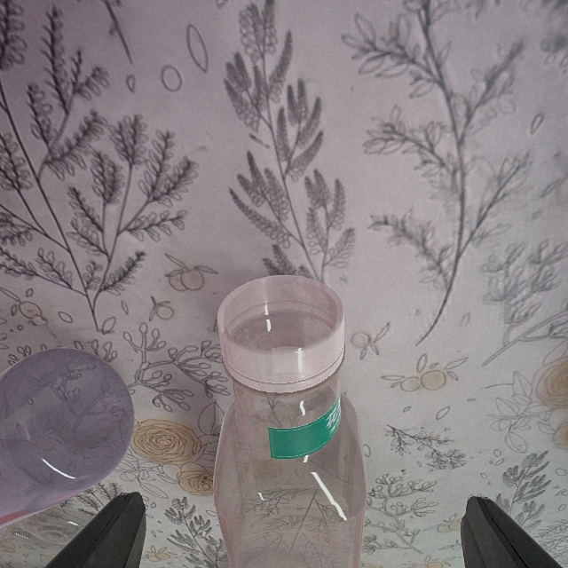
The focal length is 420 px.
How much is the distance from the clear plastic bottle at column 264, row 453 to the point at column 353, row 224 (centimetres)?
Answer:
~8.5 centimetres
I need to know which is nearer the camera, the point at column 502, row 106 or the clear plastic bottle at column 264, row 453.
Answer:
the point at column 502, row 106
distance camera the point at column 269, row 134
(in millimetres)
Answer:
~129 millimetres
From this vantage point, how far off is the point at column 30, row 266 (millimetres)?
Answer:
~159 millimetres
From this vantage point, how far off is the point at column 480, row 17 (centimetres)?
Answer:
~11.0 centimetres
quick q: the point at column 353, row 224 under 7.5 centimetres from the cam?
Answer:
no
